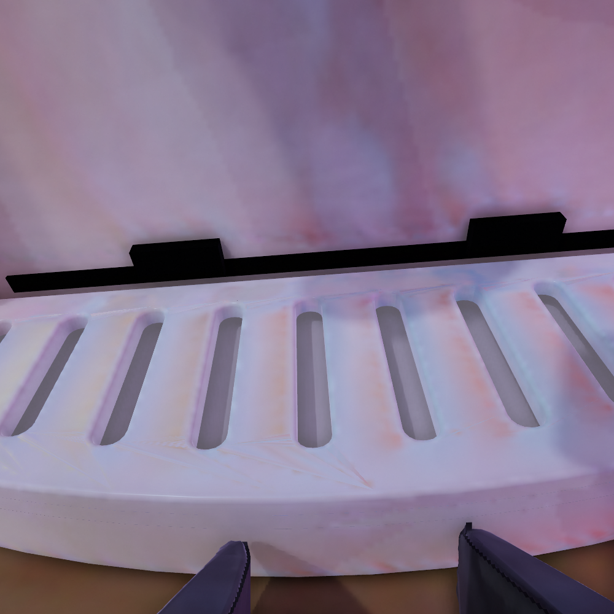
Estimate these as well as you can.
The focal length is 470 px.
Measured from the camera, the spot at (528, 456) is 7 cm away.
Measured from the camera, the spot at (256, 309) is 10 cm away.
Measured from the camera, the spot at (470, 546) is 6 cm away.
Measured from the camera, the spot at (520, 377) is 8 cm away.
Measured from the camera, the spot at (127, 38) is 8 cm away.
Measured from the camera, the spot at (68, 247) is 11 cm away.
